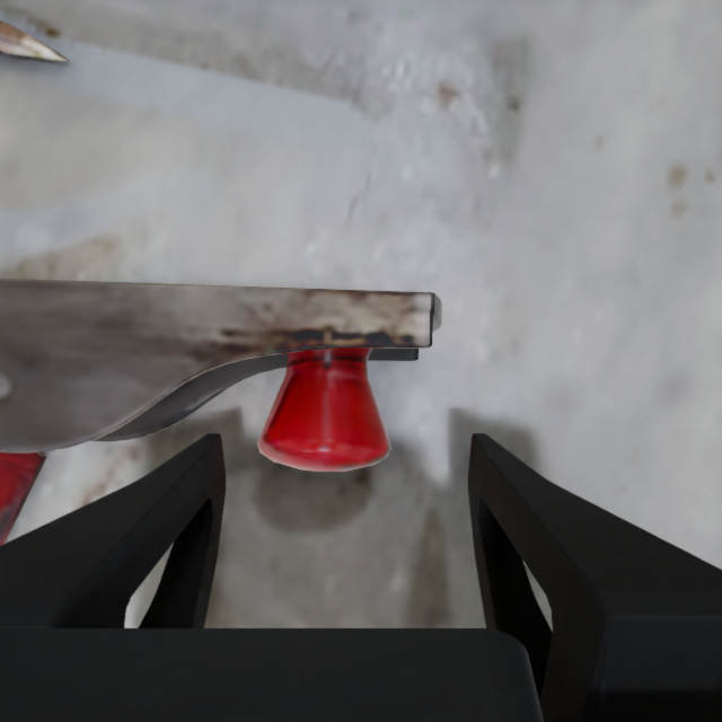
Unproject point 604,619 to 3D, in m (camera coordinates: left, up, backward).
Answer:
(-0.027, -0.029, -0.082)

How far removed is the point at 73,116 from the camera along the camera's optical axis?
201mm

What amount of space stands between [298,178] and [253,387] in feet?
0.187

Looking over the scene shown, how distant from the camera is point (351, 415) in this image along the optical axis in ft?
0.524

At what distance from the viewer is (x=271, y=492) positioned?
0.638 feet

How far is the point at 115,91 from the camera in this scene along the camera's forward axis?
7.93 inches

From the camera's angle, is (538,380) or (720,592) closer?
(720,592)

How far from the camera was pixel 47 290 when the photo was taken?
14.9 cm

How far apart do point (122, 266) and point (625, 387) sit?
0.136 meters

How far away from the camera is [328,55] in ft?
0.659

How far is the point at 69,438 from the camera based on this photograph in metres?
0.147

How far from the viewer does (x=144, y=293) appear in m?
0.148

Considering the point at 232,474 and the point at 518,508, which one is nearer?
the point at 518,508

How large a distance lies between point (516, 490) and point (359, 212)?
102 millimetres

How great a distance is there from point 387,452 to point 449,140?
0.288ft

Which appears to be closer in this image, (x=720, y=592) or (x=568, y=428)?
(x=720, y=592)

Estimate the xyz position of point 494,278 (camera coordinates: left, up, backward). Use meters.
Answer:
(-0.035, 0.022, -0.197)
